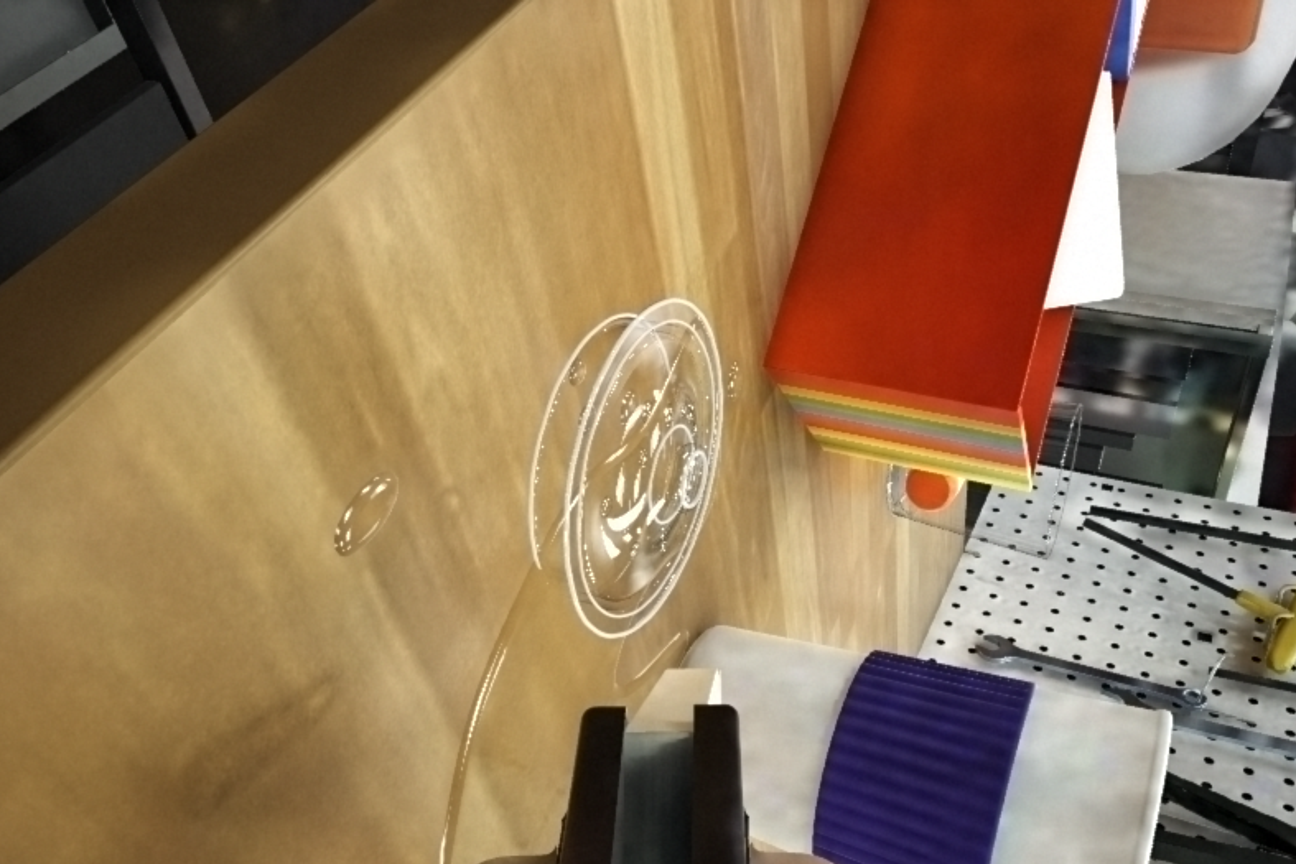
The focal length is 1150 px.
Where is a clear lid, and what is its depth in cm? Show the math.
Position in the image: (649, 384)
Endpoints: (591, 630), (656, 301)
Size in the image = sqrt((656 - 591)**2 + (630 - 301)**2) = 335 px
Actual size ~ 8.7 cm
Depth = focal length * actual size / size in the image = 1150 * 8.7 / 335 = 29.9 cm
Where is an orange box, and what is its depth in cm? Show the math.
Position in the image: (982, 144)
Endpoints: (815, 188), (1058, 245)
Size in the image = sqrt((1058 - 815)**2 + (245 - 188)**2) = 250 px
Actual size ~ 9.3 cm
Depth = focal length * actual size / size in the image = 1150 * 9.3 / 250 = 42.8 cm
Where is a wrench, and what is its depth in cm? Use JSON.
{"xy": [1160, 690], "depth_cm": 84.3}
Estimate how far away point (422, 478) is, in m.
0.241
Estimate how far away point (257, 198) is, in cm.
19.4
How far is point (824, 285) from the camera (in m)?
0.425
